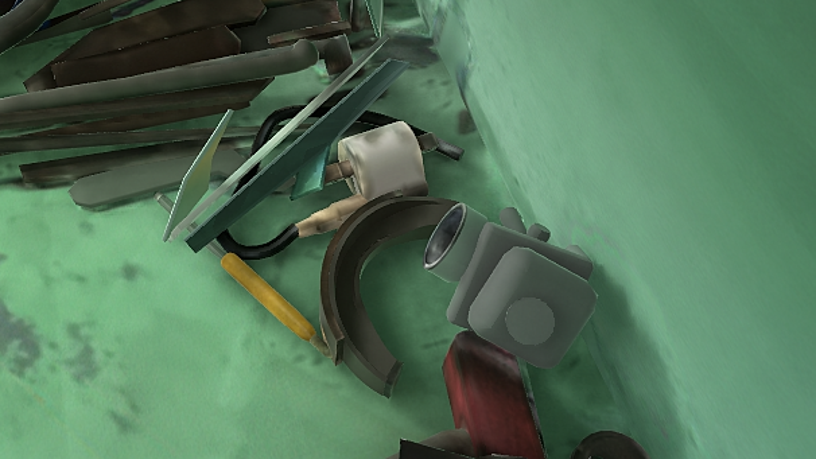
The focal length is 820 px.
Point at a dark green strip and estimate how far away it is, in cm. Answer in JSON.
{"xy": [306, 162], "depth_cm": 46.4}
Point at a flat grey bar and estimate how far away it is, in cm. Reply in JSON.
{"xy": [113, 181], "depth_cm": 47.1}
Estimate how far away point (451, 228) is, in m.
0.410
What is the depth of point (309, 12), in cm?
55.6
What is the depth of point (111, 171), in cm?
47.5
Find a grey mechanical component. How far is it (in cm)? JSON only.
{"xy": [528, 306], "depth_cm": 35.0}
